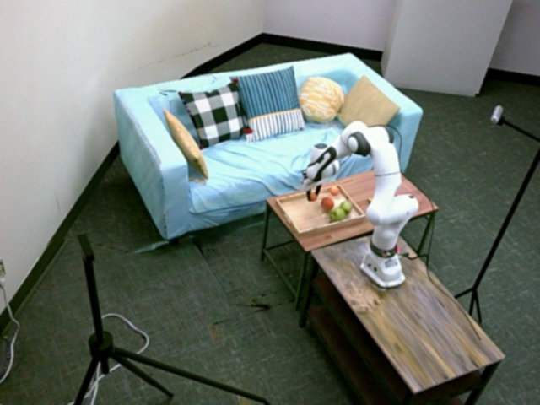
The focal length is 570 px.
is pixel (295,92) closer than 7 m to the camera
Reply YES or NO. YES.
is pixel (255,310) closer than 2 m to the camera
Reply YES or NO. NO.
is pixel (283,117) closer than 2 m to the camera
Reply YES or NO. NO.
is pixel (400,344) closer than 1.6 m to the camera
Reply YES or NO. NO.
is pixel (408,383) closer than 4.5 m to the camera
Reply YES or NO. YES.
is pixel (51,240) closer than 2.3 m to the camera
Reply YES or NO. NO.
